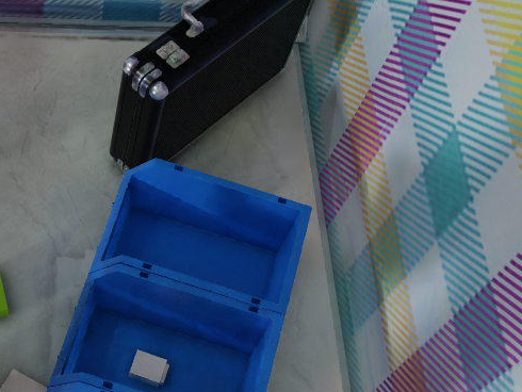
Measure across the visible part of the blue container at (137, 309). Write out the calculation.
True size ≈ 23.6 cm
Edge pixels: (71, 322), (270, 372)
Size in the image = √((270 - 71)² + (372 - 322)²) = 205 px
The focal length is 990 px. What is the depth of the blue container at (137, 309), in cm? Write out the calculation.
Distance = focal length · true size / size in the image = 990 · 23.6 / 205 = 114.0 cm
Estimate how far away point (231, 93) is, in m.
1.311
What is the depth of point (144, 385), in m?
1.198
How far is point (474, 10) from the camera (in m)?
0.956
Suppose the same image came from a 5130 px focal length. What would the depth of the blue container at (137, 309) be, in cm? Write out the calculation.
Distance = focal length · true size / size in the image = 5130 · 23.6 / 205 = 590.6 cm
